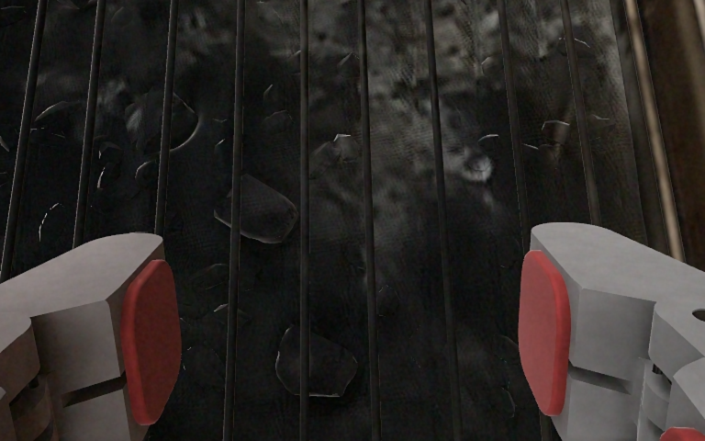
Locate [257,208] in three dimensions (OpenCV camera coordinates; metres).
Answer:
(-0.039, -0.005, 0.219)

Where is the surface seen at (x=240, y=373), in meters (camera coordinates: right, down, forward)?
(-0.044, 0.060, 0.208)

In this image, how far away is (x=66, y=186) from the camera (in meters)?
0.227

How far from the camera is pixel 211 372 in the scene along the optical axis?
8.03 inches

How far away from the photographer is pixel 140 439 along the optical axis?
0.109 meters

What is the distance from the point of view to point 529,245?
182mm

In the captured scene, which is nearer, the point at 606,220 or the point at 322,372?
the point at 322,372

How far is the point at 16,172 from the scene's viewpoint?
0.629ft

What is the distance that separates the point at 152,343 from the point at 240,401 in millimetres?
103

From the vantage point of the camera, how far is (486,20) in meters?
0.255

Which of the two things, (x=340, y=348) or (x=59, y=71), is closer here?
(x=340, y=348)

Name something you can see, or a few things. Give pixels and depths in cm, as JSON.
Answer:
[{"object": "wire grill grate", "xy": [235, 180], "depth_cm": 19.0}]

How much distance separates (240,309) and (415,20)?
160mm

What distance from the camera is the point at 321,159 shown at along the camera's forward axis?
0.750 feet

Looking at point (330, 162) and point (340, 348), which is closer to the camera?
point (340, 348)

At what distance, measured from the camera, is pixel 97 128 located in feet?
0.773

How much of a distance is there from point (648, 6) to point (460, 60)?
0.080 m
